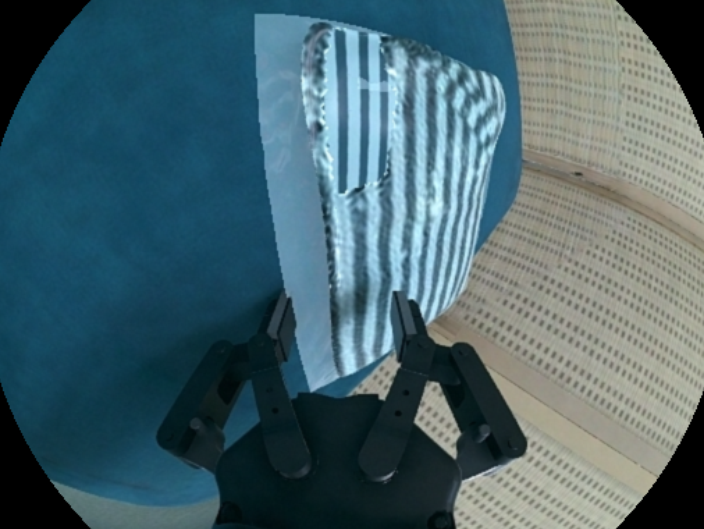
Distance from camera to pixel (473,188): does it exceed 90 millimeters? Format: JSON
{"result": true}
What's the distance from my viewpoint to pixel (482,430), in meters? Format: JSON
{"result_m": 0.069}
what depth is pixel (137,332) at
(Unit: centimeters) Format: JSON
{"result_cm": 9.7}
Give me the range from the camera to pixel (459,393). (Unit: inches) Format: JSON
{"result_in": 4.1}
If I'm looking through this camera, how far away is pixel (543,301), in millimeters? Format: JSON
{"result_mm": 369}
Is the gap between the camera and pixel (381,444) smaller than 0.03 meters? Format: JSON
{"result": false}
